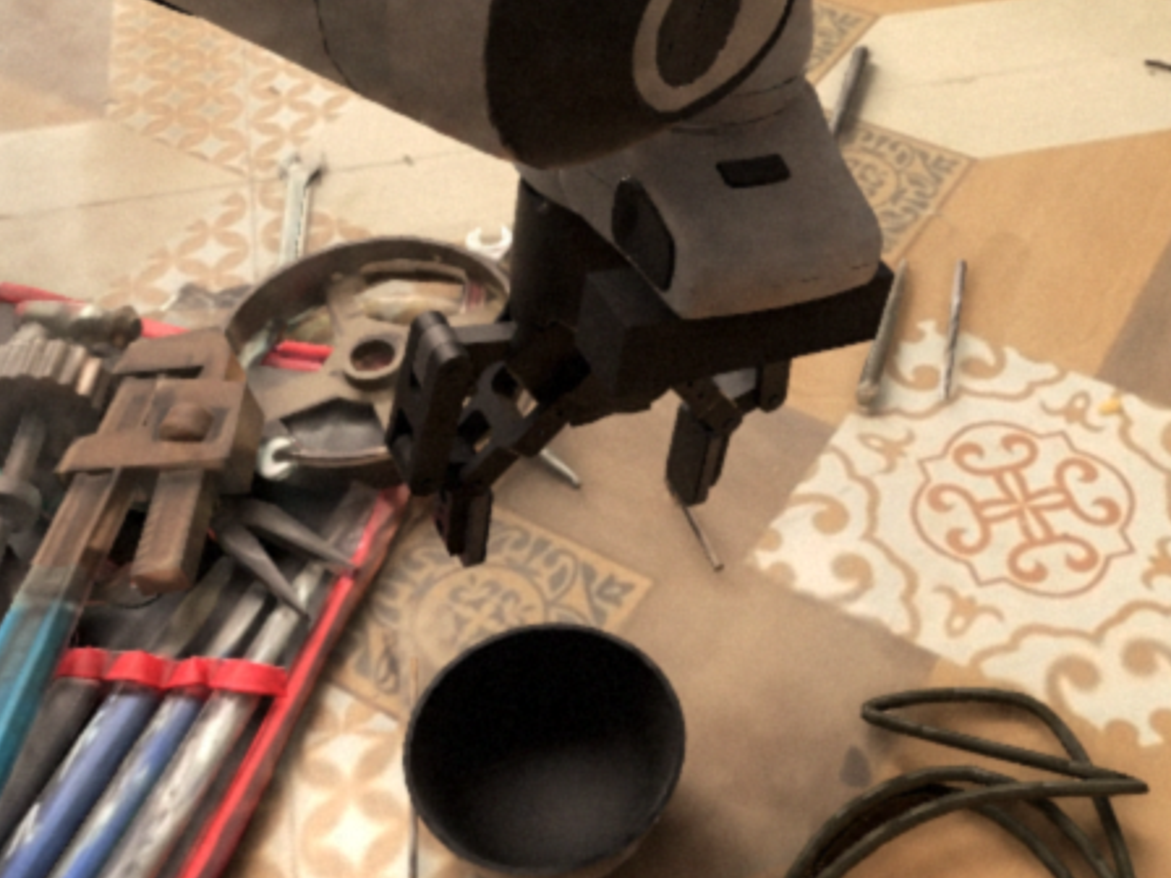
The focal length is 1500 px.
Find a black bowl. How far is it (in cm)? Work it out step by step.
Location: (529, 811)
Edges: (453, 854), (639, 649)
Span in the image = √((639 - 453)² + (854 - 649)²) = 277 px
Actual span ≈ 10.1 cm
Depth = focal length × actual span / span in the image = 1500 × 10.1 / 277 = 54.7 cm
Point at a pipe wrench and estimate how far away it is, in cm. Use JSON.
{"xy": [163, 403], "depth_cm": 65.6}
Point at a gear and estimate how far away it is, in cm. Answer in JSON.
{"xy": [32, 424], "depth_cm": 66.1}
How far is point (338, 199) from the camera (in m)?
0.84
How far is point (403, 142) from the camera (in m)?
0.88
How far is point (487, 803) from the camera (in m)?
0.56
